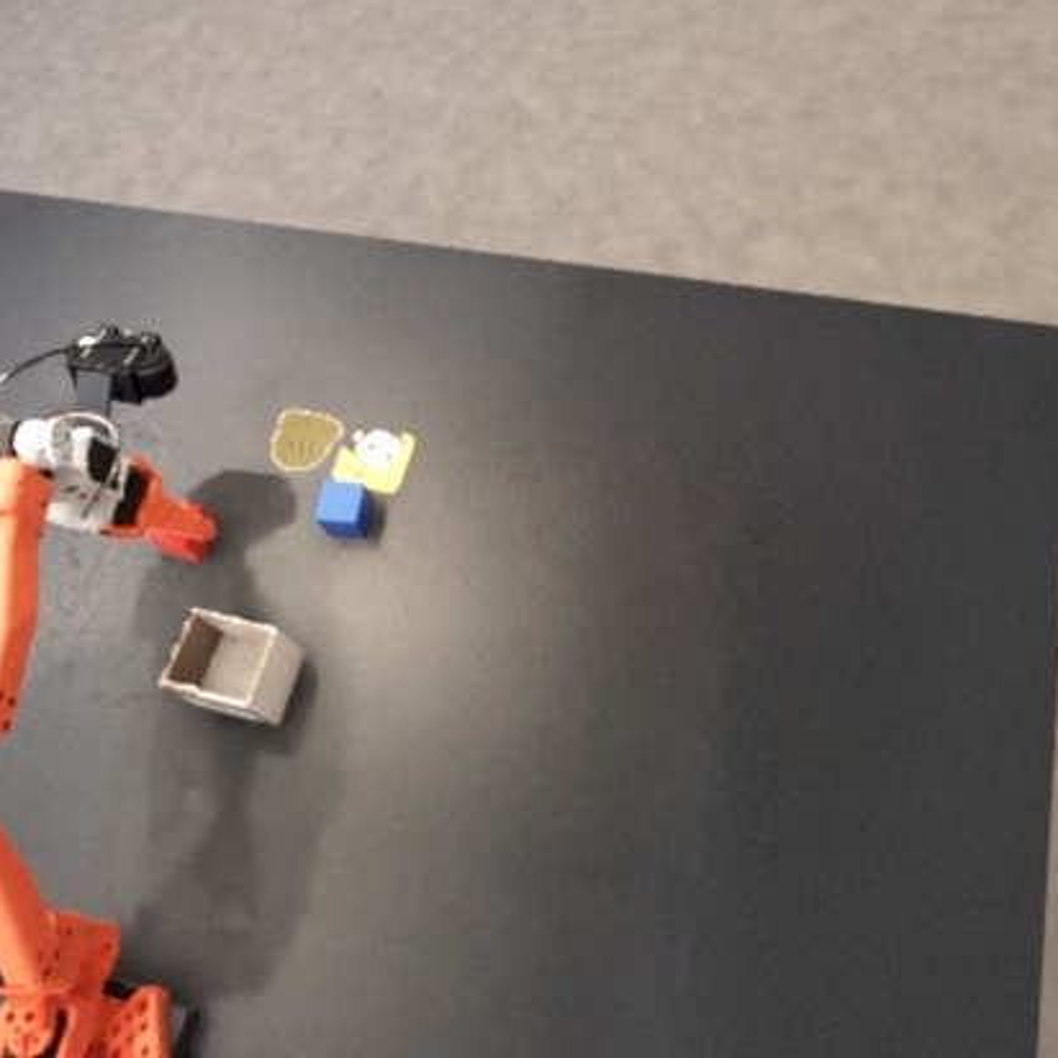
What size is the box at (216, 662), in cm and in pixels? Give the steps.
Real size ≈ 7.7 cm
Edges: (172, 651), (294, 682)
Size in pixels = √((294 - 172)² + (682 - 651)²) = 126 px
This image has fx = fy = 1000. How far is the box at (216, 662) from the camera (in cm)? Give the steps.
Depth = focal length · real size / size in pixels = 1000 · 7.7 / 126 = 61.1 cm
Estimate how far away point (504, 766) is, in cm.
58.0
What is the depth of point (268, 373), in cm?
74.9
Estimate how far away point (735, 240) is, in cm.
161.4
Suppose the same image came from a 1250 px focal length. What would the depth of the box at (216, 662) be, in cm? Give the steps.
Depth = focal length · real size / size in pixels = 1250 · 7.7 / 126 = 76.4 cm
